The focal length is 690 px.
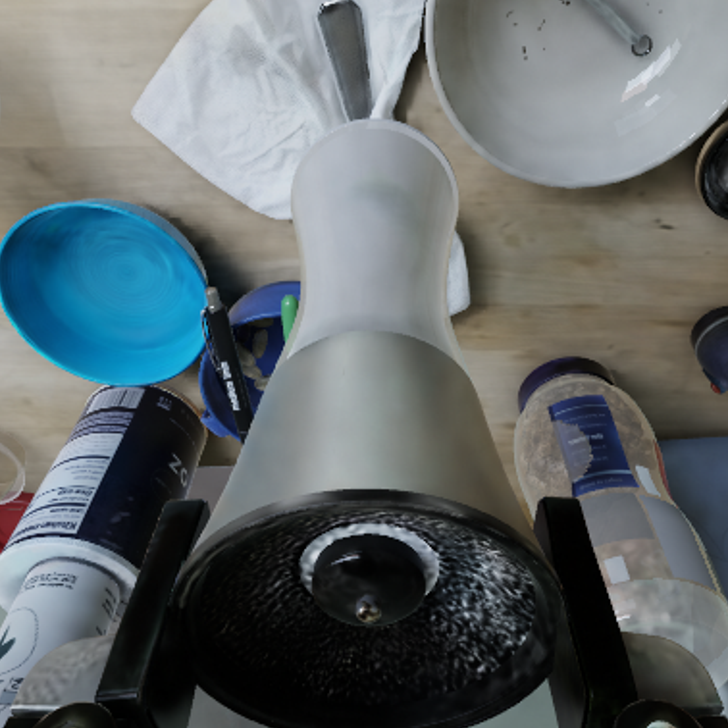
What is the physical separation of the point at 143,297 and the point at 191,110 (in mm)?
121

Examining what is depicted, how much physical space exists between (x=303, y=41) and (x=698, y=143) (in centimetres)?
21.2

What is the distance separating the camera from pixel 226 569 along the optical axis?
0.363 feet

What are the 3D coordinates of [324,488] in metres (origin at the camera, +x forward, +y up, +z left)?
(0.095, -0.017, 0.005)

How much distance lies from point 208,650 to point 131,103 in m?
0.321

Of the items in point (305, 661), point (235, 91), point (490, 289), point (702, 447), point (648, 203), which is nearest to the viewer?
point (305, 661)

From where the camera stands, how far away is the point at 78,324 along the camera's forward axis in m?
0.431

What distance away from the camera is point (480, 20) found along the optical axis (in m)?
0.317

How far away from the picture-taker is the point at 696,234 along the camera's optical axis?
39.1 centimetres

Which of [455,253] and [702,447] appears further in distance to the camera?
[702,447]

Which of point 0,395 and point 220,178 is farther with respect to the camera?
point 0,395

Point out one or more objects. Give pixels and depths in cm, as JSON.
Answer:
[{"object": "white cloth", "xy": [237, 83], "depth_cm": 35.3}, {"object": "metal utensil", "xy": [349, 70], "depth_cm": 34.2}]

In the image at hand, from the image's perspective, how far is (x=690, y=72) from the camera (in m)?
0.315

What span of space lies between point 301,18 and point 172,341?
0.203 metres

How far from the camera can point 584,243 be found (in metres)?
0.397

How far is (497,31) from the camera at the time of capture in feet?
1.060

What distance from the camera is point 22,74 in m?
0.357

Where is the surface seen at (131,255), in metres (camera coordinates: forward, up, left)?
(0.410, 0.064, 0.135)
